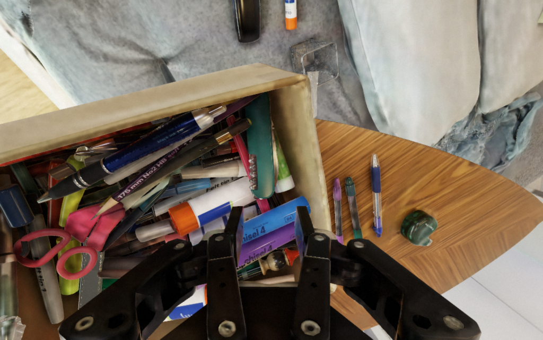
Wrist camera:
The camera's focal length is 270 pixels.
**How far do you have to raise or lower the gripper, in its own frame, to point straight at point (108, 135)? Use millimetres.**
53 millimetres up

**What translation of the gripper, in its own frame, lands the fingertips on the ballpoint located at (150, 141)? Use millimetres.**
78 millimetres left, then 50 millimetres up, then 12 millimetres forward

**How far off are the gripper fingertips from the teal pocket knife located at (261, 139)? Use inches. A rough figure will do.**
3 inches

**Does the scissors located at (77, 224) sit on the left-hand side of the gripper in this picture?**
yes

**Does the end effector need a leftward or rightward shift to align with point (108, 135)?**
left

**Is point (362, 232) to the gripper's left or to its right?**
right

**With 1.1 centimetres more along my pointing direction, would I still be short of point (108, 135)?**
yes

